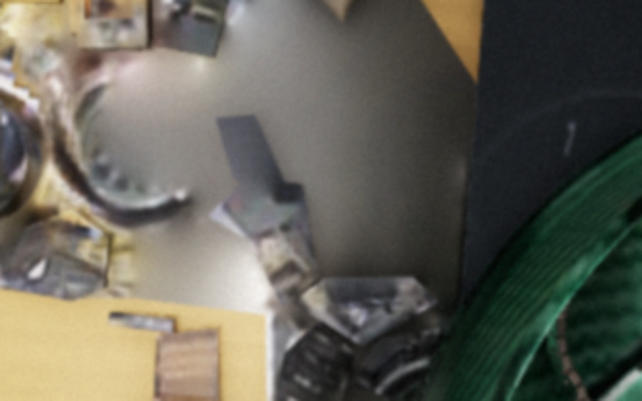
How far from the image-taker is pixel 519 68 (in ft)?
0.672

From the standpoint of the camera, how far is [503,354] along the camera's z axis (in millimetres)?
160

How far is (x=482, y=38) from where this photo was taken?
20.6 centimetres

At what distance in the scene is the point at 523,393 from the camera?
0.195 metres

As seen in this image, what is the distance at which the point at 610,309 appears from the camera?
0.195 metres

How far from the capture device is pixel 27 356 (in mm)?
209

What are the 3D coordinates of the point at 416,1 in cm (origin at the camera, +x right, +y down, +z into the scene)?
(2.7, -5.3, 20.8)

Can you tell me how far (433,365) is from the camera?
0.197 m

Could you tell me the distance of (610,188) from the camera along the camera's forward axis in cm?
18.2

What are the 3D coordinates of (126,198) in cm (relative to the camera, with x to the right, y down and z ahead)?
(-5.1, 0.1, 20.9)

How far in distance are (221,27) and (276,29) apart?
1.5cm

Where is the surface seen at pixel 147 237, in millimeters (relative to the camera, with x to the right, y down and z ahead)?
(-46, 11, 208)

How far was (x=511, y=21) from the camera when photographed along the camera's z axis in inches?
8.09
